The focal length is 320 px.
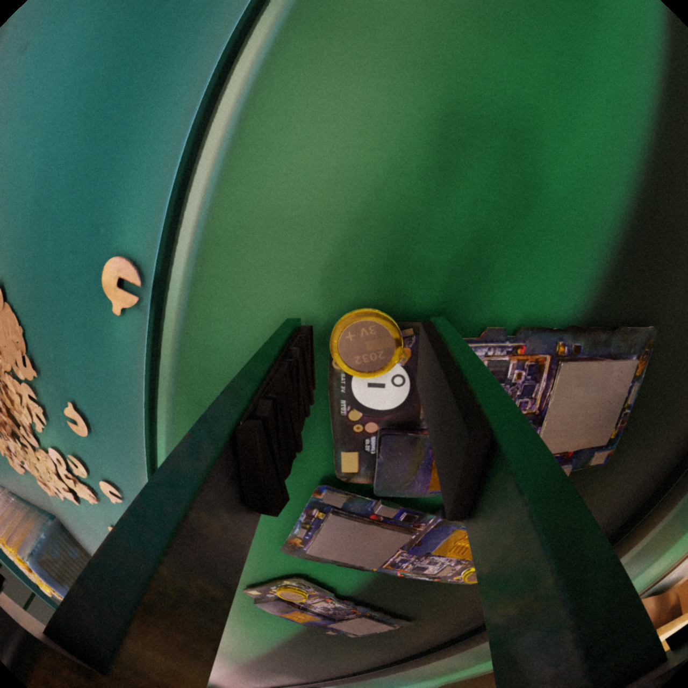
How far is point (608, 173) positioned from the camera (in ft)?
0.231

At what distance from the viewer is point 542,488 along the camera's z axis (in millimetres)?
27

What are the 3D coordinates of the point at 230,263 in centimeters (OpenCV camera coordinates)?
(-3.5, -2.5, 9.4)

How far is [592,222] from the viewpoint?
0.256 ft

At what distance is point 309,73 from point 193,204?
0.175 feet

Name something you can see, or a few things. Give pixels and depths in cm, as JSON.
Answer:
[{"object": "slotted disc", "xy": [118, 263], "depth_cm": 8.5}, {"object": "dark circuit board", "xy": [355, 538], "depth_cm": 13.0}, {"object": "yellow rimmed round module", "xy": [370, 337], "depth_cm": 9.0}]

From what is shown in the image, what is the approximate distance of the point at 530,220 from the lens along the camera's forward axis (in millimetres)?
81

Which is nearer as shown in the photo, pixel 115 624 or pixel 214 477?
pixel 115 624

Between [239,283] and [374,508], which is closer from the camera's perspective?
[239,283]

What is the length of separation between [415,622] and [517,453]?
0.282 metres

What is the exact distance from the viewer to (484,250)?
0.086 m

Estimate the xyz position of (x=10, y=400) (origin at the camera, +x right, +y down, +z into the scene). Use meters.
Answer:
(-0.213, 0.036, 0.124)

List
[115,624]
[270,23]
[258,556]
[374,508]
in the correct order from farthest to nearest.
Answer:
1. [258,556]
2. [374,508]
3. [270,23]
4. [115,624]

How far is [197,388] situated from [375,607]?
0.683 ft

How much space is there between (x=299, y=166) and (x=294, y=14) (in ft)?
0.176

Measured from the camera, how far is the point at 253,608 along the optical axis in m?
0.207

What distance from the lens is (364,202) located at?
84 millimetres

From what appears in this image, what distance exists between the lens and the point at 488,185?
79mm
